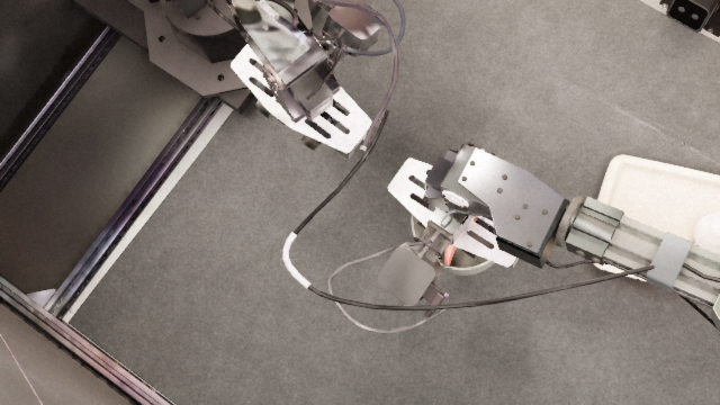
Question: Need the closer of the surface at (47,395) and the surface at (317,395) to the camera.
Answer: The surface at (47,395).

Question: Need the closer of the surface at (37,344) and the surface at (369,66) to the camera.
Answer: The surface at (37,344).

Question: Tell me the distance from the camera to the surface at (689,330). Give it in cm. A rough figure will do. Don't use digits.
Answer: One hundred eighteen centimetres.

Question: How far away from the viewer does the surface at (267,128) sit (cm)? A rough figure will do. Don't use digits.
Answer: One hundred thirty centimetres.

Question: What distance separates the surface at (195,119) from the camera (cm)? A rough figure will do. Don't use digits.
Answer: One hundred twenty-nine centimetres.

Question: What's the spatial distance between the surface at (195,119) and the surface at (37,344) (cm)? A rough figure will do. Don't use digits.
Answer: Thirty-four centimetres.

